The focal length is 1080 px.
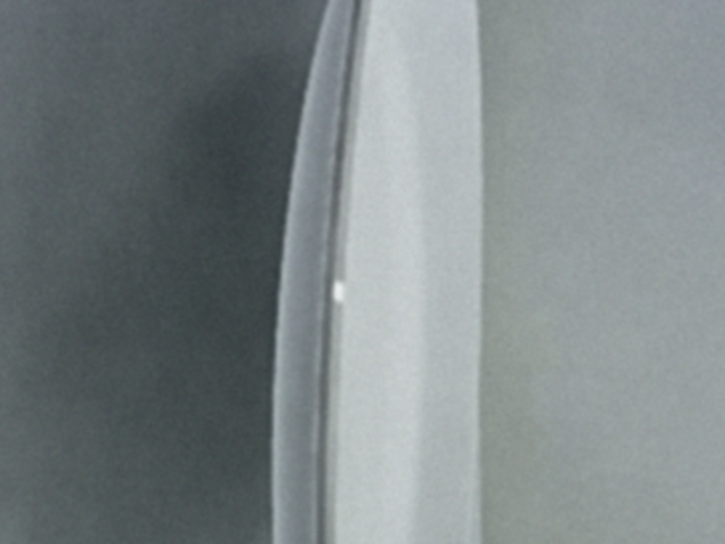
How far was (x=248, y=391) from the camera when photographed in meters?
0.404

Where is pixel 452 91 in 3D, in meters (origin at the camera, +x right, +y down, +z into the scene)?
(0.033, -0.066, 0.414)

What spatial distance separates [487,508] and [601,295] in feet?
0.667

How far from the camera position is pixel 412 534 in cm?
41.2

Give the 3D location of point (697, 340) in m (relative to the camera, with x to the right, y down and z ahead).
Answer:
(0.208, 0.044, 0.682)

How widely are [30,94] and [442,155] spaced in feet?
0.616

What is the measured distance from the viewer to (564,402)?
2.416ft

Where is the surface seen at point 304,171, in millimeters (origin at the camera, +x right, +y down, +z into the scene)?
(-11, -18, 202)

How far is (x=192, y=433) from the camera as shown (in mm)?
366

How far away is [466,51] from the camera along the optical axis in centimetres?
41.0

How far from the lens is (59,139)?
0.286m

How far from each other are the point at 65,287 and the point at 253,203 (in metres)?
0.114

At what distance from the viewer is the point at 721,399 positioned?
2.275 feet

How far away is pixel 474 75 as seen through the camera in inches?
16.62

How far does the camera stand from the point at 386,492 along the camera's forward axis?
34.9 centimetres
